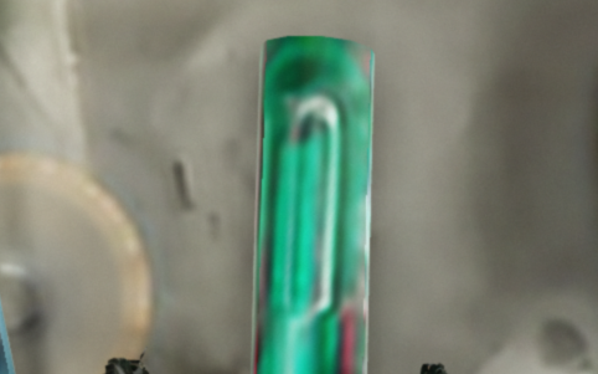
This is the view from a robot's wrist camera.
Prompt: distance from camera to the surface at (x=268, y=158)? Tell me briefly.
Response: The scene depth at the surface at (x=268, y=158) is 10.3 cm.

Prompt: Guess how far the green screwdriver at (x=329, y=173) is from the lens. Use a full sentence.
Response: From the viewpoint of this photo, the green screwdriver at (x=329, y=173) is 9.9 cm away.

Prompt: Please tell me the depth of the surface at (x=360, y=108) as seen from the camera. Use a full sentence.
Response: The estimated depth of the surface at (x=360, y=108) from the camera is 10.2 cm.

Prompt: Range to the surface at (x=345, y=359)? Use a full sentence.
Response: Relative to the camera, the surface at (x=345, y=359) sits at a depth of 10.0 cm.

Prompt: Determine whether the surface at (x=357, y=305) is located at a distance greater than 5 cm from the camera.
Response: yes

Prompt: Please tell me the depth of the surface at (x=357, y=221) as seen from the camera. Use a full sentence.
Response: Measured from the camera, the surface at (x=357, y=221) is 10.2 cm away.

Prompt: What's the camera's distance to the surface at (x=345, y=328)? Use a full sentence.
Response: From the lens, the surface at (x=345, y=328) is about 10.0 cm away.

